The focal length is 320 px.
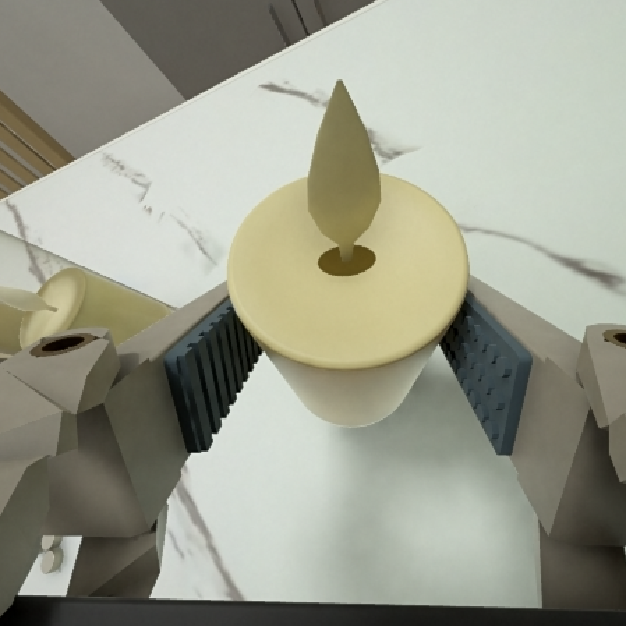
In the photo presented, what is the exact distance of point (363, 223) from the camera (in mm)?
56

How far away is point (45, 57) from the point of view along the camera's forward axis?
4.385 feet

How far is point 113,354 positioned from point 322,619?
37mm

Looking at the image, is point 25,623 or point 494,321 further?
point 494,321

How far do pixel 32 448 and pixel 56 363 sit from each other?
13 millimetres

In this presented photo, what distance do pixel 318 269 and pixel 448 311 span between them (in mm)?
27

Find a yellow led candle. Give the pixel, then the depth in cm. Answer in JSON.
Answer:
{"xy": [331, 250], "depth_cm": 6.8}

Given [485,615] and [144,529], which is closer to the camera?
[485,615]

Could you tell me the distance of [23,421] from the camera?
29mm

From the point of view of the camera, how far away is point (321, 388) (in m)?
0.07

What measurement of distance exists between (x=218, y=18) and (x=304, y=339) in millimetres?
1010

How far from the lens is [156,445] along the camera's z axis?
0.159 feet

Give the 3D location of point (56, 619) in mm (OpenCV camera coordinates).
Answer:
(-13, 17, 19)

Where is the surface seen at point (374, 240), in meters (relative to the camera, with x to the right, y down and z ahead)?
(0.014, -0.016, 0.068)

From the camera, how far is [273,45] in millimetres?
805

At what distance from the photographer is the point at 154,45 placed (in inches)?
32.93

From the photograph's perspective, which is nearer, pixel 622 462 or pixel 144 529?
pixel 622 462

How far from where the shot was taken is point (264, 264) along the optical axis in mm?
66
